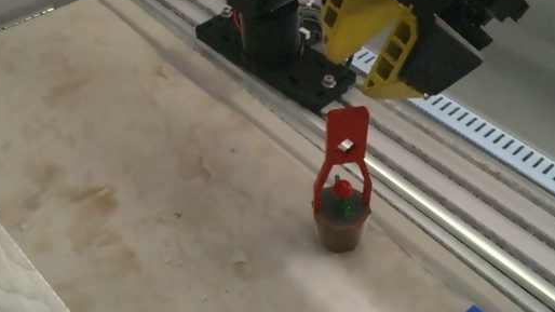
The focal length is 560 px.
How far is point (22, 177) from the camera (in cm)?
51.3
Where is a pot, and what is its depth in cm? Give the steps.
Position in the image: (335, 221)
Endpoints: (316, 178), (371, 180)
Apparent span = √((371 - 316)² + (180 - 178)²) = 55 px
True span ≈ 4.2 cm
Distance = focal length × true span / apparent span = 560 × 4.2 / 55 = 42.8 cm
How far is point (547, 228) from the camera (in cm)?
46.7
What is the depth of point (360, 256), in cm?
45.0
